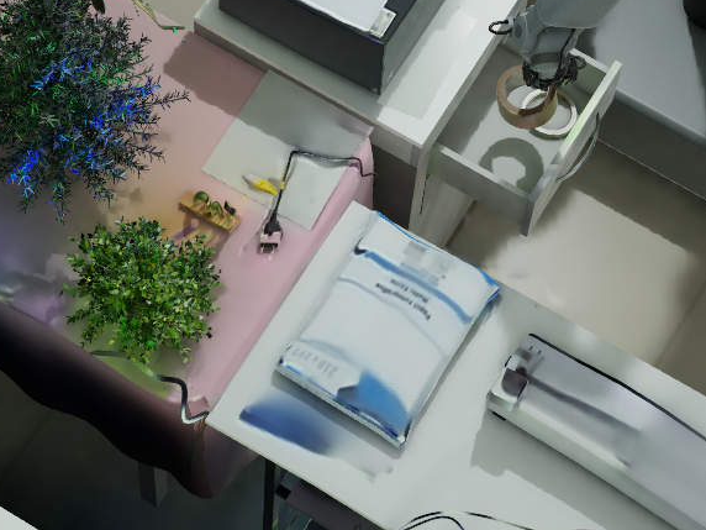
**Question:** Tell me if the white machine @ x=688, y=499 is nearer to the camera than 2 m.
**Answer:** No.

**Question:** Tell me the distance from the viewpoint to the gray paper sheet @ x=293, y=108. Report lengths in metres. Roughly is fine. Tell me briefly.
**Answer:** It's roughly 4.5 m from the lens.

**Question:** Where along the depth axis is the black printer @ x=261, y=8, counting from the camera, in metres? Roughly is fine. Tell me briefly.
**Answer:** Depth: 4.5 m.

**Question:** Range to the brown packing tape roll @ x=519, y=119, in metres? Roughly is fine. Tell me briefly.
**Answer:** About 4.6 m.

